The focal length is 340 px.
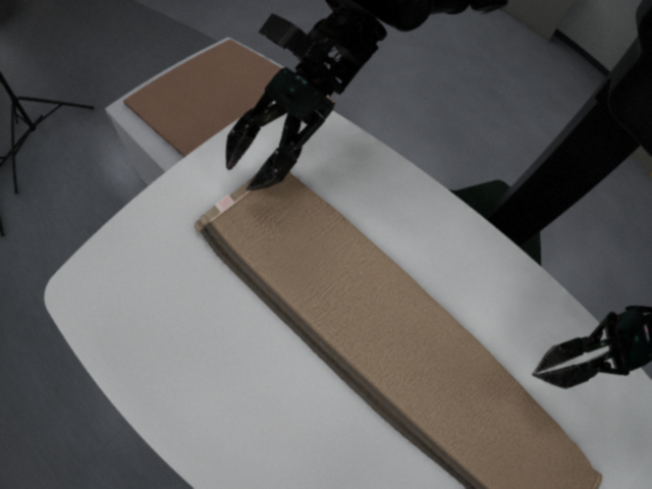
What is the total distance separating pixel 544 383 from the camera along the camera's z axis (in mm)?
426

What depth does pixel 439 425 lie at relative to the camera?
0.380 metres

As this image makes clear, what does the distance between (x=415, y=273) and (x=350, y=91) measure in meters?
1.600

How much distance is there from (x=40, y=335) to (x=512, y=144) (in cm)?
269.6

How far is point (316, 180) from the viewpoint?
52.9 cm

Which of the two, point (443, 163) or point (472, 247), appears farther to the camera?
point (443, 163)

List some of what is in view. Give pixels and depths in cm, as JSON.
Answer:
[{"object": "long brown strip", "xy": [415, 337], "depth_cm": 42.8}, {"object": "light stand", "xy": [31, 125], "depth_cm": 129.2}]

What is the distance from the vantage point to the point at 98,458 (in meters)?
0.868

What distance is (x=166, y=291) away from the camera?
1.374ft

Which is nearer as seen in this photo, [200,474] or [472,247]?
[200,474]

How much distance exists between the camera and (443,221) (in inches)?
20.80

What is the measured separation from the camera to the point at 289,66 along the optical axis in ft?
5.994

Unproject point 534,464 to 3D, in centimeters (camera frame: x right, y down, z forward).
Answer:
(31.1, 32.8, 35.8)

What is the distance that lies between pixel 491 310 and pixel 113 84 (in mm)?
2250

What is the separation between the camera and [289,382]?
15.44 inches

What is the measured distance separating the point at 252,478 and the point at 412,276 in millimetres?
351

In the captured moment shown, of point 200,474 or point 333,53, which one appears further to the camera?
point 333,53

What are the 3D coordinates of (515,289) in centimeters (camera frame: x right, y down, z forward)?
(31.4, 7.5, 49.2)
